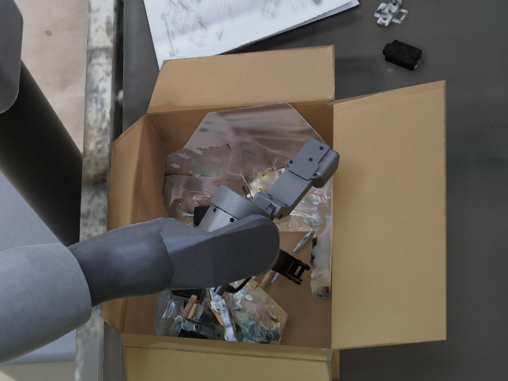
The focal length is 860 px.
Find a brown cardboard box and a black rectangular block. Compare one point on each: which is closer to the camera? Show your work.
Brown cardboard box: pixel (400, 139), depth ≈ 96.6 cm
Black rectangular block: pixel (404, 57), depth ≈ 116.5 cm
Compare the depths: 96.6 < 116.5
Closer to the camera: brown cardboard box
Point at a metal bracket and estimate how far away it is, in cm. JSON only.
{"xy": [393, 11], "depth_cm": 120.9}
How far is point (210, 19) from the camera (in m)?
1.269
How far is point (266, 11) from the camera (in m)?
1.253
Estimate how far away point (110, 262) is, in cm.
74.8
